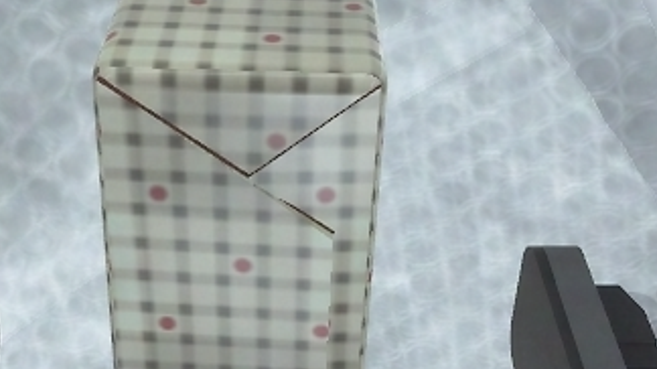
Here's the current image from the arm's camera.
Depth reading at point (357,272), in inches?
4.8 in
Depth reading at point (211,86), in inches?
4.2 in
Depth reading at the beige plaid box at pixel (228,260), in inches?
4.7 in
